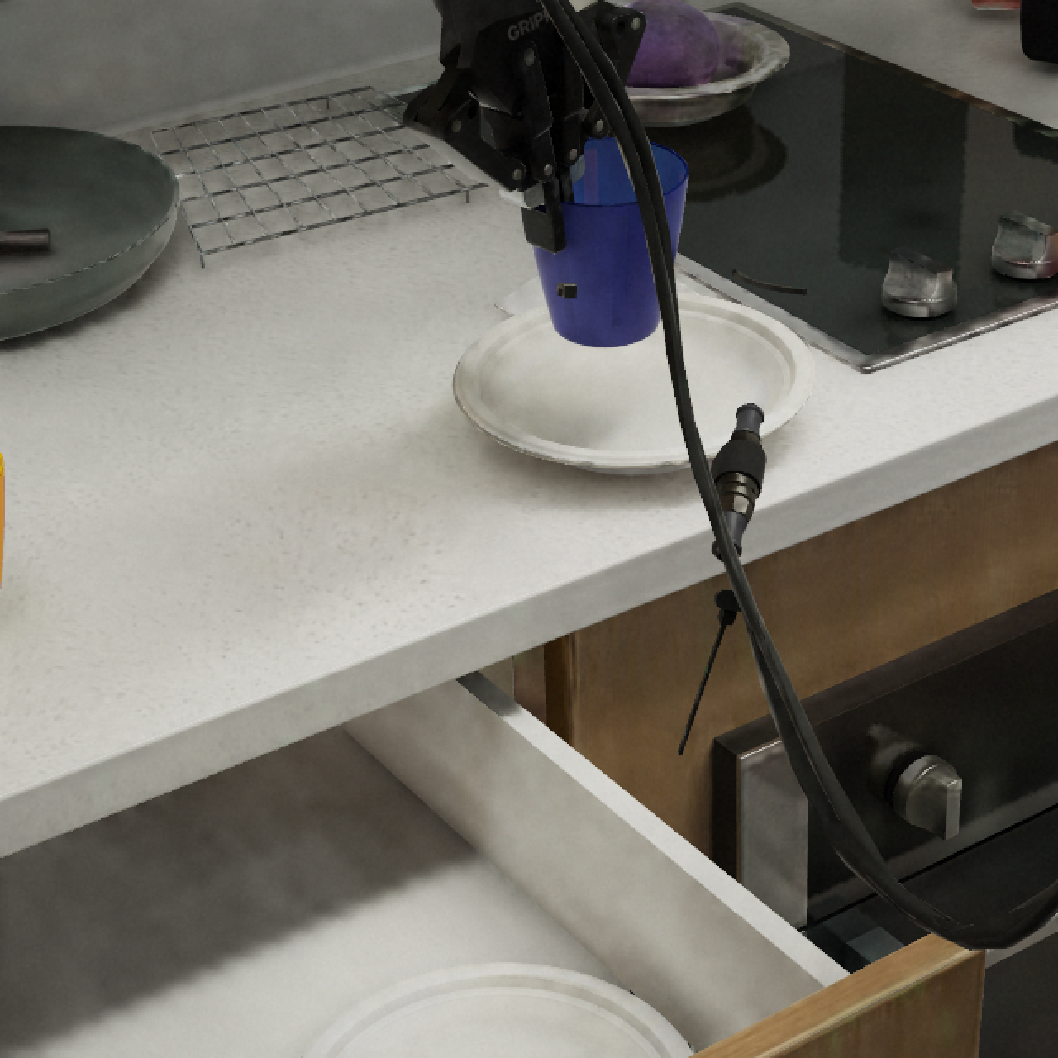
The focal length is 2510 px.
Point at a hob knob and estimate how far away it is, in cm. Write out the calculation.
Location: (926, 285)
Edges: (884, 278), (957, 293)
Apparent size = √((957 − 884)² + (293 − 278)²) = 75 px
True size ≈ 4.0 cm
Distance from the camera = focal length × true size ÷ apparent size = 2510 × 4.0 ÷ 75 = 133.9 cm
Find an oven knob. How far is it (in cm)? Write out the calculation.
Location: (928, 776)
Edges: (889, 773), (960, 807)
Apparent size = √((960 − 889)² + (807 − 773)²) = 79 px
True size ≈ 4.0 cm
Distance from the camera = focal length × true size ÷ apparent size = 2510 × 4.0 ÷ 79 = 127.1 cm
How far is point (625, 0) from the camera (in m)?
1.81
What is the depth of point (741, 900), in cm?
103.5
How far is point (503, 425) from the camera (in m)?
1.20
